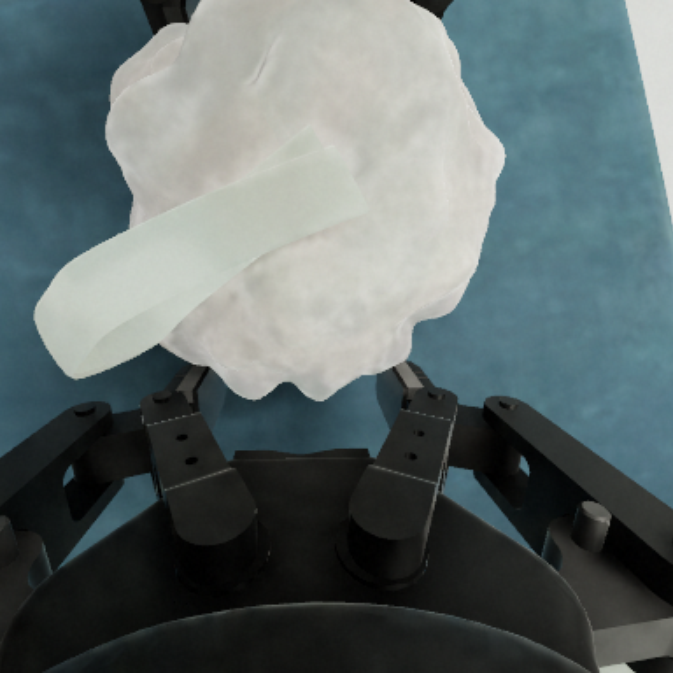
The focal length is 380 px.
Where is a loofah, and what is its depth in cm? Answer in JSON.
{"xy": [251, 247], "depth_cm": 7.6}
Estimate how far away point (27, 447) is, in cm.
8.6
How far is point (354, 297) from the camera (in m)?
0.101
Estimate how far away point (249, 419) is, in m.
0.212
